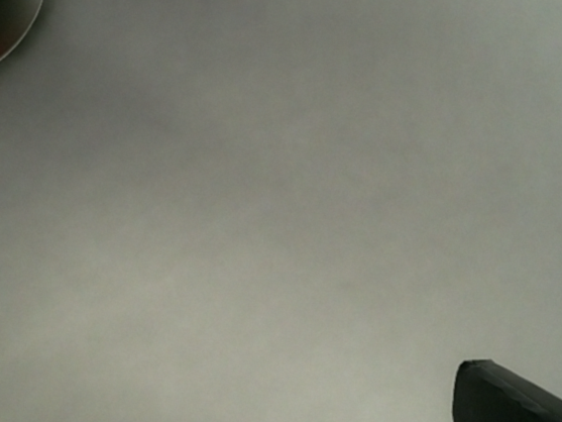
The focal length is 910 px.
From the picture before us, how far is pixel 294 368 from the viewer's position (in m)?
0.203

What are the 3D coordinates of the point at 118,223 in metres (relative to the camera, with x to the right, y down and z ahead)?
(-0.039, 0.003, 0.213)

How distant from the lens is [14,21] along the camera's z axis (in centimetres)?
21.9

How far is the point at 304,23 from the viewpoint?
0.242m

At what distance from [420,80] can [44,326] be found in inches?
4.48

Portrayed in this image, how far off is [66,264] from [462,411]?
0.103m

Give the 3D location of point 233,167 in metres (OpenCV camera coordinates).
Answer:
(-0.012, -0.011, 0.223)

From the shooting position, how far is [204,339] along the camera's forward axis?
20.4 cm

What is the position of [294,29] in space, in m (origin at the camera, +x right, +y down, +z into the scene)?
(0.003, -0.048, 0.241)

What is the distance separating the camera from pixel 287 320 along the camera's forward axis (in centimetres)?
20.8

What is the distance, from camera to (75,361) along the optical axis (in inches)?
7.80

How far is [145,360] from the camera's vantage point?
0.200 meters

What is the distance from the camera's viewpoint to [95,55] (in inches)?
9.13

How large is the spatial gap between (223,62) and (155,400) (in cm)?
9.0

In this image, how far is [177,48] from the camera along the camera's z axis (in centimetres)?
23.5
